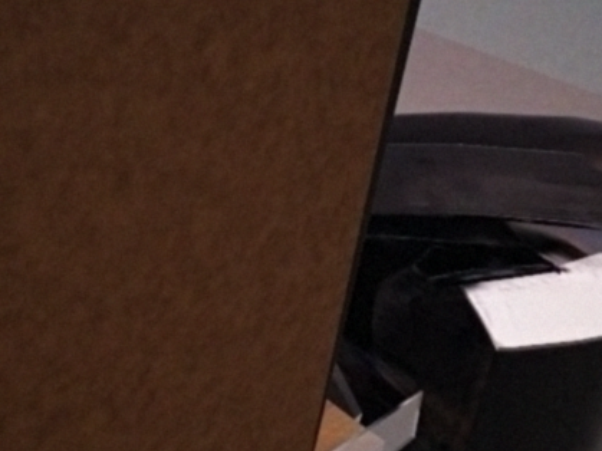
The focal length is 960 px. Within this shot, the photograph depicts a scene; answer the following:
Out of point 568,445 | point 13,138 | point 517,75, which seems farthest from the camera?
point 517,75

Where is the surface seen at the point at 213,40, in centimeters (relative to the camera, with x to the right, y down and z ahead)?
(-1.9, -4.0, 20.5)

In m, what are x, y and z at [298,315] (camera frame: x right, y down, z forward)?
(-0.001, 0.028, 0.304)

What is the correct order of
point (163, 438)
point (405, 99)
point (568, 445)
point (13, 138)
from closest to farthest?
point (13, 138), point (163, 438), point (568, 445), point (405, 99)

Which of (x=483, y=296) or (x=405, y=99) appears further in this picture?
(x=405, y=99)

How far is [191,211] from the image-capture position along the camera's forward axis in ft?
0.76

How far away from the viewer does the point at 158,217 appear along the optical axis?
22.1 centimetres

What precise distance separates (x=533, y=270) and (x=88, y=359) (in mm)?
454

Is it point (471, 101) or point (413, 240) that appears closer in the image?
point (413, 240)

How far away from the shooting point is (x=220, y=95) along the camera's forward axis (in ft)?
0.71

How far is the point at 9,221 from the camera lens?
0.601 feet

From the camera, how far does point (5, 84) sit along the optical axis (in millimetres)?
166

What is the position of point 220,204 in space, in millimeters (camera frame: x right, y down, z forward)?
(-20, -5, 238)

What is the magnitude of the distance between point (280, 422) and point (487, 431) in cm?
32.9

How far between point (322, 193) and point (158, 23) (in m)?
0.10

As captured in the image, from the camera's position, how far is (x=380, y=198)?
60.6cm

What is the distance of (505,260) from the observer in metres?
0.62

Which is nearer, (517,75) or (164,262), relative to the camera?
(164,262)

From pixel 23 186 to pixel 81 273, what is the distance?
33mm

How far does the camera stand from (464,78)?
2.898ft

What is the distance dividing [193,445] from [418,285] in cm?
32.6

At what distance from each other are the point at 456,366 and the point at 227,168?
395 mm

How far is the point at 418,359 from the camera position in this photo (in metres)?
0.61
